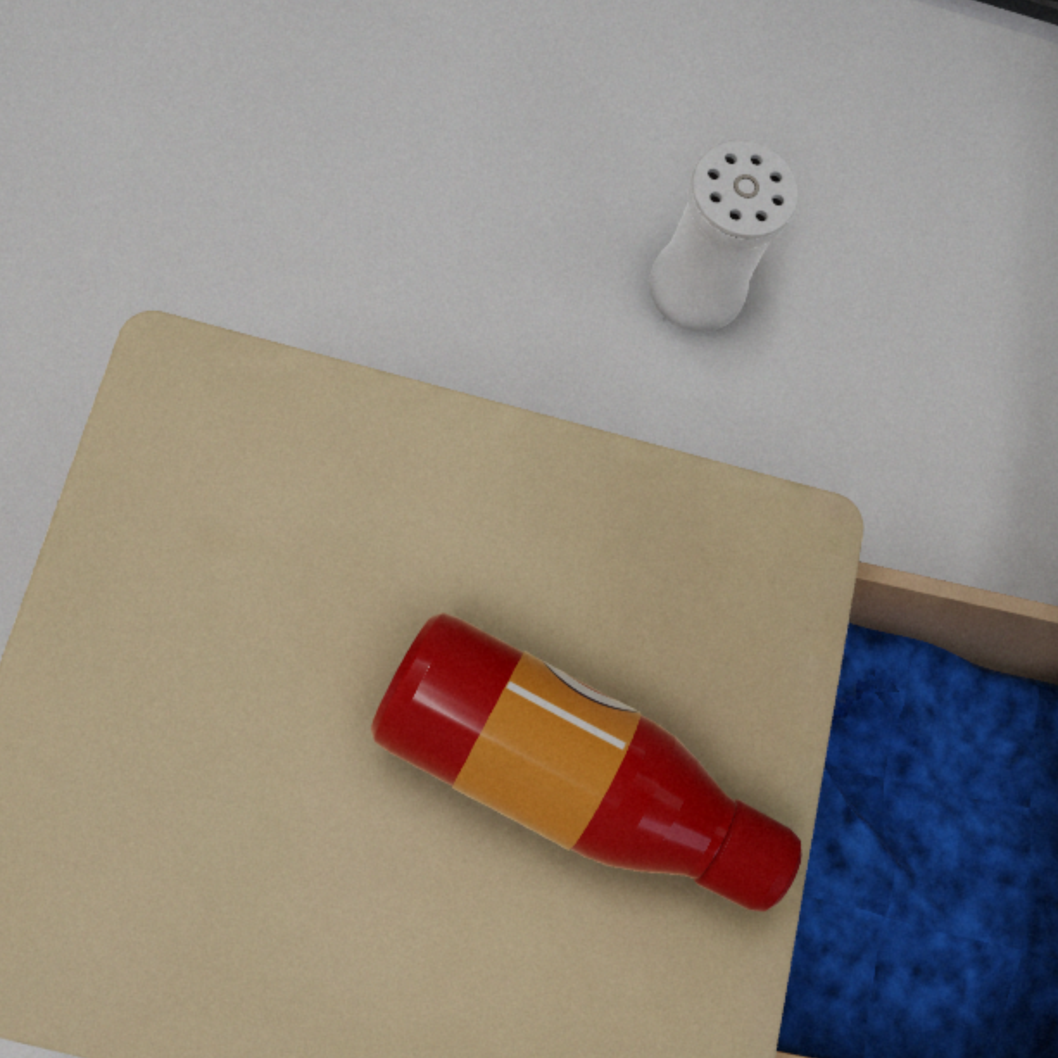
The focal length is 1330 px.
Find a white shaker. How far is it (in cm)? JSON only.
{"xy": [756, 185], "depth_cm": 35.9}
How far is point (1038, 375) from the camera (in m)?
0.419
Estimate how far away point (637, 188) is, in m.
0.420
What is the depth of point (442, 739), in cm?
23.5
